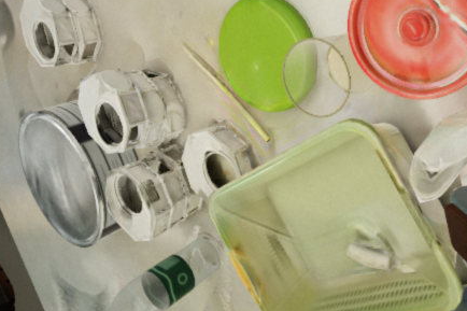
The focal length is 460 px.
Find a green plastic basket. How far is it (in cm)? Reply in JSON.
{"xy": [343, 195], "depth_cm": 58.0}
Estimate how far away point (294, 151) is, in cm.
48.8
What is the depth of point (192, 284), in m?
0.721
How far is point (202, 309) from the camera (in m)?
0.860
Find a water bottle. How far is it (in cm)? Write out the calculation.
Location: (172, 280)
Edges: (150, 268), (176, 302)
Span in pixels = √((176 − 150)² + (302 − 268)²) = 43 px
Actual span ≈ 6.5 cm
Distance = focal length × actual span ÷ span in pixels = 460 × 6.5 ÷ 43 = 69.5 cm
